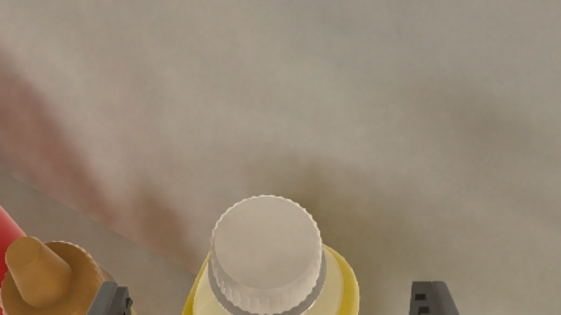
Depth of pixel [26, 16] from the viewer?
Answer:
252 mm
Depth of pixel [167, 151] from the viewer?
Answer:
284 mm
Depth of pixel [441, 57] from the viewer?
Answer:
160 mm
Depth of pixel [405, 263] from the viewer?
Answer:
254 mm
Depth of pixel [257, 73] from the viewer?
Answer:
205 mm
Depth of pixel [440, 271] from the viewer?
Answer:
244 mm
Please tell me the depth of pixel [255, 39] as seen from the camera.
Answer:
191 mm
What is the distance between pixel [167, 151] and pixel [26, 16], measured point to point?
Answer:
78 mm
